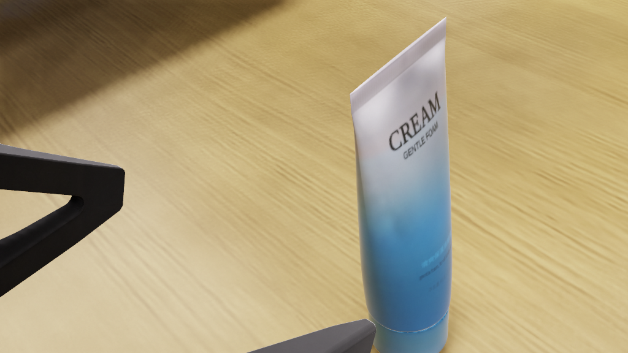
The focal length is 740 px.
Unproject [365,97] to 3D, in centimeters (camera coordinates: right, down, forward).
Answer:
(1.5, -2.3, 21.5)

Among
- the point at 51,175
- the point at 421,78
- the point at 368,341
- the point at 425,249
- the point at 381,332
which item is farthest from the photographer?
the point at 381,332

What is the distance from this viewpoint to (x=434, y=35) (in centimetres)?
23.6

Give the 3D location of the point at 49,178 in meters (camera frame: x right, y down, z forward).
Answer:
(-0.072, 0.001, 0.199)

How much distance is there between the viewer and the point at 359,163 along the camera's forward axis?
226 millimetres

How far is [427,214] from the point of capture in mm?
249

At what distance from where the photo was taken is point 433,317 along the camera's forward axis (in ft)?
0.908

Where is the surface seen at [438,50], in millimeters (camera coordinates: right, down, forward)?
(41, -41, 241)

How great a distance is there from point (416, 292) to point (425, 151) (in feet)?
0.180

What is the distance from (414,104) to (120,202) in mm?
96

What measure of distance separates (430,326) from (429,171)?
0.070 meters

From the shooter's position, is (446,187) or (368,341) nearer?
(368,341)

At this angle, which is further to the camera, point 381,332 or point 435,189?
point 381,332

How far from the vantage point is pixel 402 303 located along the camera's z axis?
0.267 meters

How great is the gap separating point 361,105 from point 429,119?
0.034 meters

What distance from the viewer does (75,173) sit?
8.07 inches

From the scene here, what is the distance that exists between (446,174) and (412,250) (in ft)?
0.095

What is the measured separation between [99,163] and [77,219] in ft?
0.057

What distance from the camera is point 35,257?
0.680 feet

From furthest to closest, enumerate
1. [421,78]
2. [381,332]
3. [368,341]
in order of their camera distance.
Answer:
[381,332] → [421,78] → [368,341]

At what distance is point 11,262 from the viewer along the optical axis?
202 millimetres

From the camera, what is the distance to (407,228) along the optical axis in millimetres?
246
